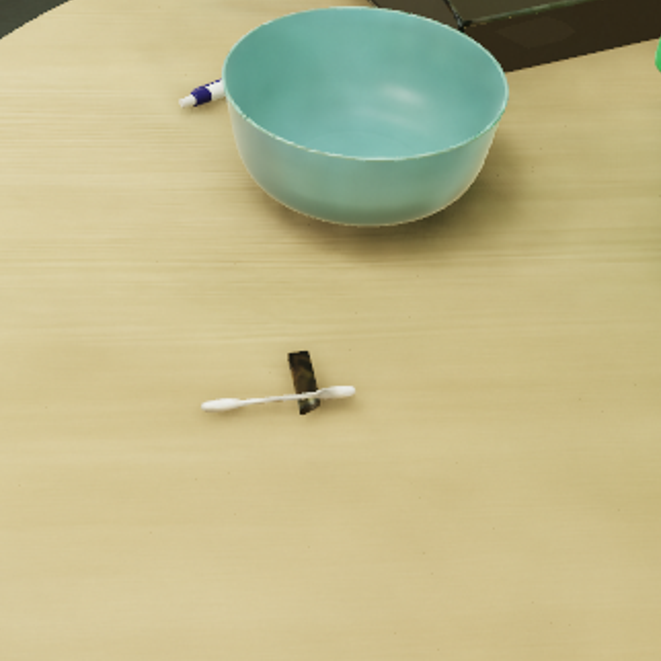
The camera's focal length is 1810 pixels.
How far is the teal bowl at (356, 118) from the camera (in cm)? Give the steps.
True span ≈ 16.5 cm
Edge pixels: (229, 115), (502, 115)
Span in the image = 502 − 229 = 273 px
Depth = focal length × true span / span in the image = 1810 × 16.5 / 273 = 109.4 cm
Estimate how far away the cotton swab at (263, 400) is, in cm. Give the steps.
True span ≈ 8.1 cm
Edge pixels: (201, 407), (354, 390)
Span in the image = √((354 − 201)² + (407 − 390)²) = 154 px
Depth = focal length × true span / span in the image = 1810 × 8.1 / 154 = 95.2 cm
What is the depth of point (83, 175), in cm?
110.8
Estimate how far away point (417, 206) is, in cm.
104.9
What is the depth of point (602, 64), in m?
1.232
